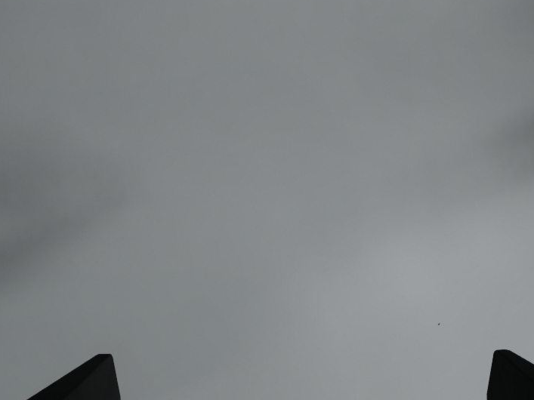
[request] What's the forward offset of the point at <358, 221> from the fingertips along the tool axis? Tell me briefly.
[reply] The point at <358, 221> is 17.7 cm ahead.
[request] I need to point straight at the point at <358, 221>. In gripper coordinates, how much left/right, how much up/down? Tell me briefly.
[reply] You'd move 3.5 cm right and 5.1 cm down.
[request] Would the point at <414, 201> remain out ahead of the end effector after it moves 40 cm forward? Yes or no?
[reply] no
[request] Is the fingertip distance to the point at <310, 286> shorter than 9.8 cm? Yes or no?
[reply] no
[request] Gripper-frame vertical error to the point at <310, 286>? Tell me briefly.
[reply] It's 8.8 cm down.
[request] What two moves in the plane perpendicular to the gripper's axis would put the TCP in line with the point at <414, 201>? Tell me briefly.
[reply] The gripper should go 6.8 cm right and 4.4 cm down.
